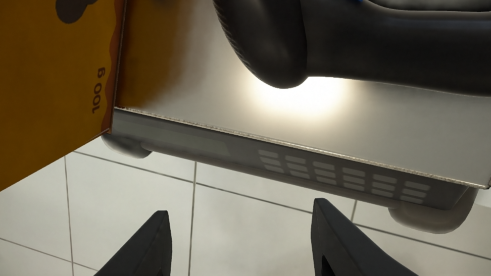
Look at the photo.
Measured sideways from the fingers, the position of point (x=63, y=36) is 3.8 in left.
Point (x=483, y=99) lies roughly 7.1 in from the fingertips.
The Euclidean distance from the gripper fingertips to point (x=35, y=35) is 6.4 in.
